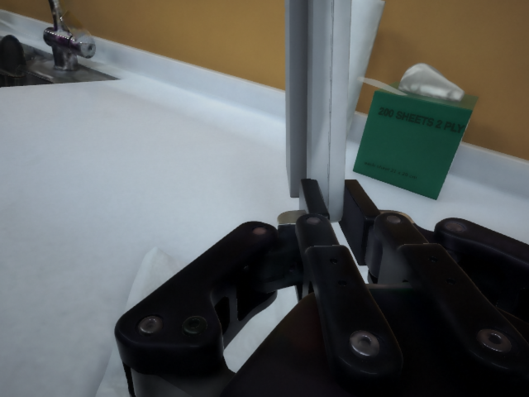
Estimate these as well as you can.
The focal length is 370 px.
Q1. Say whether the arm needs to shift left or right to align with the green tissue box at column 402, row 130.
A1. Right, judging by the image.

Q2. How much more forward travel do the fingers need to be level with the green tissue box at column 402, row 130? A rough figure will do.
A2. Approximately 0.30m.

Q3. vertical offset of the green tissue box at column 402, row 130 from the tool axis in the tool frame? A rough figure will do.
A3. You'd move 0.05m down.

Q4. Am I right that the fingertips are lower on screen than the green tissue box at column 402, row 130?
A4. Yes.

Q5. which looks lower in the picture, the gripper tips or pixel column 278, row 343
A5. Pixel column 278, row 343 is lower in the picture.

